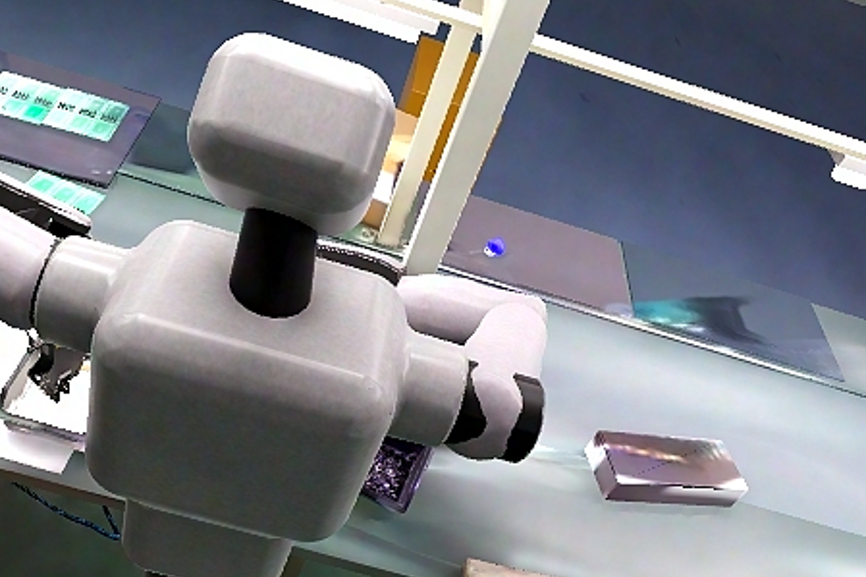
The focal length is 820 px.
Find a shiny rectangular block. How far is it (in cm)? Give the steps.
Pixel: (704, 477)
Edges: (590, 464), (740, 473)
Size in pixels = sqrt((740 - 590)^2 + (473 - 464)^2) = 150 px
True size ≈ 26.9 cm
Distance from the camera = focal length * true size / size in pixels = 820 * 26.9 / 150 = 147.1 cm
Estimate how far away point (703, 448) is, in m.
1.46
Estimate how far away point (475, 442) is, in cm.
75.1
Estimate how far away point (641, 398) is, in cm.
160.3
